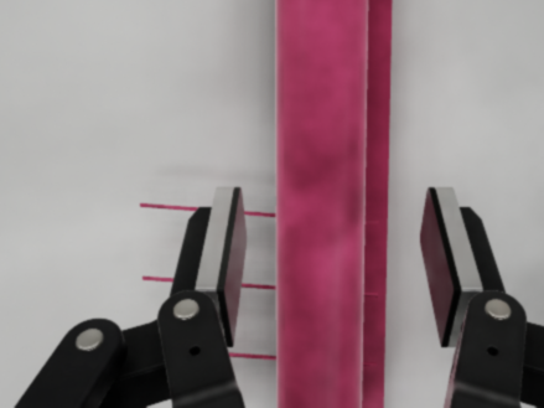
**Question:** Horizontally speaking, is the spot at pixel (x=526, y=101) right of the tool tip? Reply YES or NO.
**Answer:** YES

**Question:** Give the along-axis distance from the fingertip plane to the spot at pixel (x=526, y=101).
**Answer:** 5.4 centimetres

